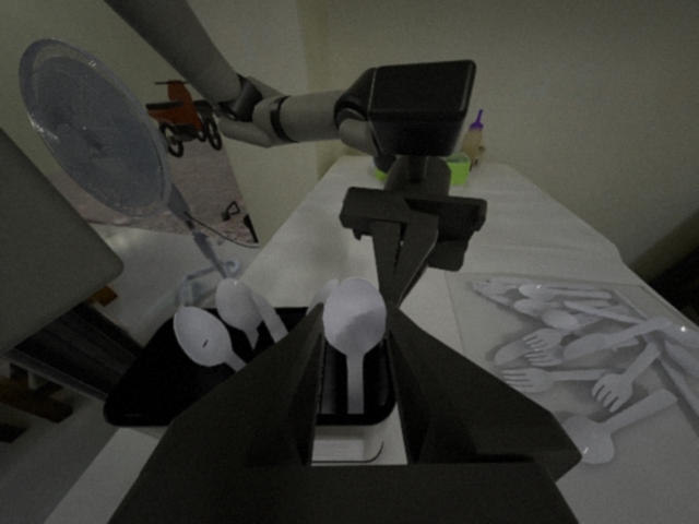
**Could you estimate how far the white spoon @ column 352, row 335 is from the camera? Roughly is fine.**
12 cm

**Compute the depth difference, the beige squeeze bottle @ column 470, row 139 minus pixel column 405, row 277. Roughly is fine.**
60 cm

**How far away does the standing fan @ column 75, row 138 sit from the point where this was shot? Roughly is fine.**
57 cm

**is pixel column 249, row 142 behind pixel column 224, row 289 depth-wise
Yes or no?**
yes

**Distance of the white knife @ column 276, row 324 from the lens? Roughly is fine.**
18 cm

**What is the distance between the camera and pixel column 11, row 283? Roughly is fine.**
23 cm

